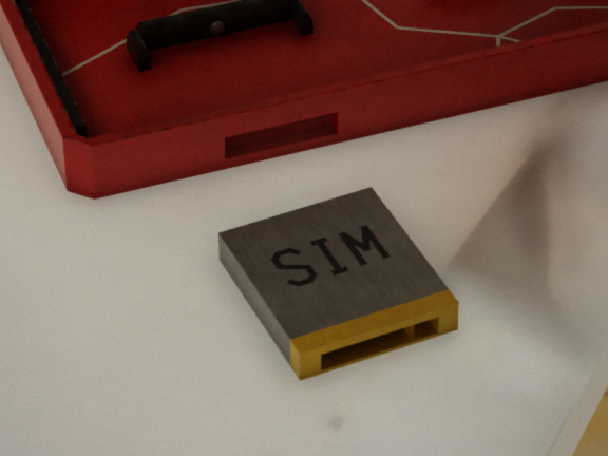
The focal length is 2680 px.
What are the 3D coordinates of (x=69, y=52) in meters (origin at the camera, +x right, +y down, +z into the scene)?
(-0.058, -0.043, 0.660)

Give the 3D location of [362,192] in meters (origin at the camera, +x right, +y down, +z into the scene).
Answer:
(0.013, -0.008, 0.608)

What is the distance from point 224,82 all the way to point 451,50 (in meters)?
0.057

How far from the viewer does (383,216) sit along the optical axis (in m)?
0.601

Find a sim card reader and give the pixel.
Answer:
[321,312]

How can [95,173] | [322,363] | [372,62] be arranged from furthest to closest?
1. [372,62]
2. [95,173]
3. [322,363]

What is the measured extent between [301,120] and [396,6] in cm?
5.2

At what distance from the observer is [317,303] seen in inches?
22.81

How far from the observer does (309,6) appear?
2.210 ft

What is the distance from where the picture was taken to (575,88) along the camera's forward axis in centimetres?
65.0

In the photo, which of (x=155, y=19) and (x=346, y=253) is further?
(x=155, y=19)

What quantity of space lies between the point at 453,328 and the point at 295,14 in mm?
116

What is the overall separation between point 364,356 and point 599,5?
141 mm

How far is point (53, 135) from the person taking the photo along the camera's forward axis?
2.043ft

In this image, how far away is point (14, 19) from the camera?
0.647 m

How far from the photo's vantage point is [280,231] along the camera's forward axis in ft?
1.961

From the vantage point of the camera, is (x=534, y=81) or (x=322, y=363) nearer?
(x=322, y=363)

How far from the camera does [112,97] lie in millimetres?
646
